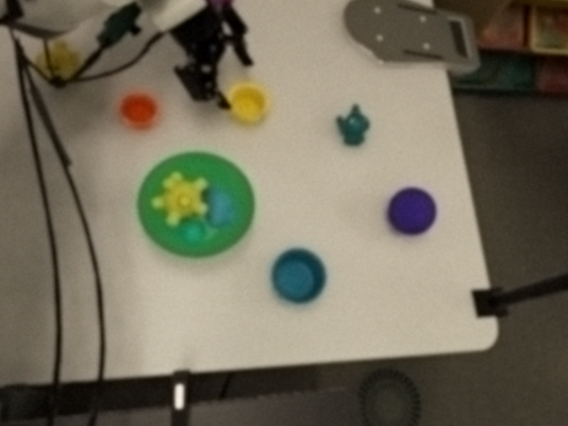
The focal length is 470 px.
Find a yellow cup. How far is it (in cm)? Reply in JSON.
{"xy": [245, 100], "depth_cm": 79.8}
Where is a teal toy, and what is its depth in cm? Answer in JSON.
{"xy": [351, 138], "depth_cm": 80.4}
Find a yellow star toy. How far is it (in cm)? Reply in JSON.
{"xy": [183, 198], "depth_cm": 62.0}
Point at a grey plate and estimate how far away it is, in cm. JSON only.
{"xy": [442, 37], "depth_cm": 95.9}
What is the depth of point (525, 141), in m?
1.823
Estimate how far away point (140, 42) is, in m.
0.787
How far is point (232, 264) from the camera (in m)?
0.692
